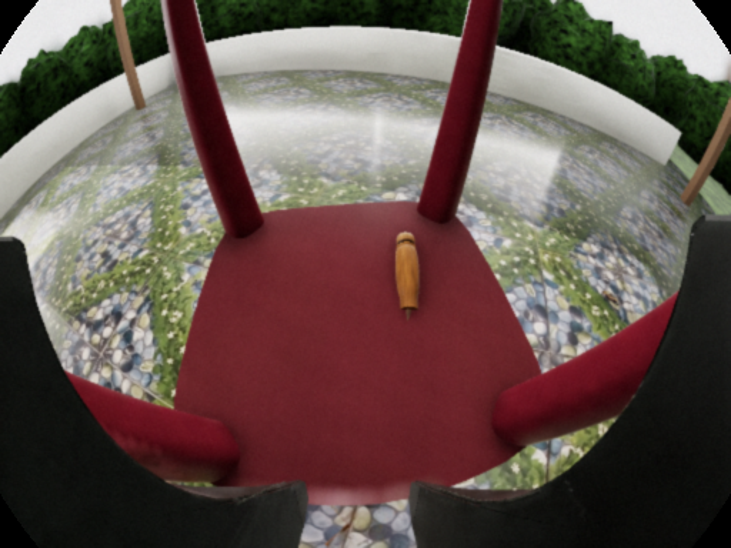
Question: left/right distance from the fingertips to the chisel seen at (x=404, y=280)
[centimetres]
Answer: 3.6cm right

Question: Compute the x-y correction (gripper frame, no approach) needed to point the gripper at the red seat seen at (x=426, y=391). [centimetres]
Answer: 4.6cm right and 2.1cm down

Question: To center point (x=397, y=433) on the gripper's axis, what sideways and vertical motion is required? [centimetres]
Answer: 2.4cm right and 4.1cm down

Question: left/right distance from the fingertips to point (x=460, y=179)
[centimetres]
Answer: 10.0cm right

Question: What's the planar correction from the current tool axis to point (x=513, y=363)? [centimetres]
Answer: 12.1cm right and 1.1cm down

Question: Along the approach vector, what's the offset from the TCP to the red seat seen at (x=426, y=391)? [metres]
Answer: Around 0.105m

